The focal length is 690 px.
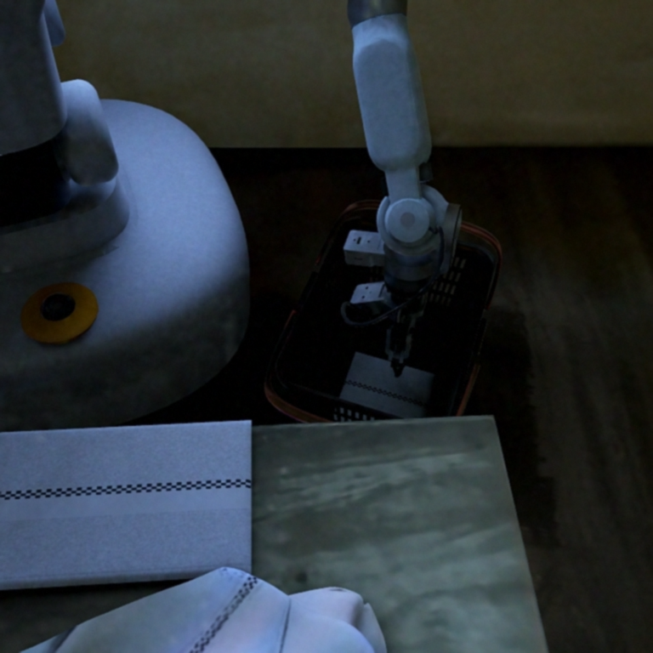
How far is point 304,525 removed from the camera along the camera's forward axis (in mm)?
614

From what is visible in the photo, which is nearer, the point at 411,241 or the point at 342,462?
the point at 342,462

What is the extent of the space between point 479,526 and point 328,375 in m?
0.56

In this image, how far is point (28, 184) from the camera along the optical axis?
79.2cm

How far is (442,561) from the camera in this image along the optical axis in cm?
59.8

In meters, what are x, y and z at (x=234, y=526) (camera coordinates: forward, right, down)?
(0.603, -0.081, 0.175)

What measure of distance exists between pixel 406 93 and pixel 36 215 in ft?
1.54

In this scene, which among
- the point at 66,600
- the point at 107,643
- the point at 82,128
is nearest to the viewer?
the point at 107,643

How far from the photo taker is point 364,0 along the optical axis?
2.728 ft

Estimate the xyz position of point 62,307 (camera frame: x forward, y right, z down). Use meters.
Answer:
(0.868, -0.332, -0.024)

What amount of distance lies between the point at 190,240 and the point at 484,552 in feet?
1.91

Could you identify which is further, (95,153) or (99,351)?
(99,351)

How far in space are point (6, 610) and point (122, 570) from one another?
0.10m

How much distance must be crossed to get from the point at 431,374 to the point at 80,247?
576mm

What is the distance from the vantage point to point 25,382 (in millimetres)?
868

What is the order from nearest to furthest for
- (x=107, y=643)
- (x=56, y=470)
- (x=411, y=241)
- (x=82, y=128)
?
(x=107, y=643) < (x=56, y=470) < (x=82, y=128) < (x=411, y=241)

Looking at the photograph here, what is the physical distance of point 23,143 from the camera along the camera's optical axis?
72.5cm

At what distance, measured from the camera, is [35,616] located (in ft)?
1.86

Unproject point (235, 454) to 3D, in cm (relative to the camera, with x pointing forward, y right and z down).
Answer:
(64.5, -8.4, 11.9)

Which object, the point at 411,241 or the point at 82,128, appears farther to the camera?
the point at 411,241

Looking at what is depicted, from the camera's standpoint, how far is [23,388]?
0.87 m

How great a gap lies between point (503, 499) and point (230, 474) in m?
0.25

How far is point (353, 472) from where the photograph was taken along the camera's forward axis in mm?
646
